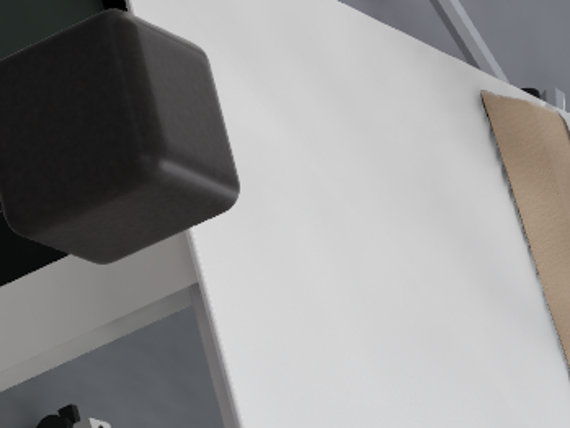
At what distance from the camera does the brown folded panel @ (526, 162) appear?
It's roughly 14.7 feet from the lens.
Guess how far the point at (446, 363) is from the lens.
Somewhere near 13.7 feet.
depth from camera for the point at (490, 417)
About 13.8 feet.
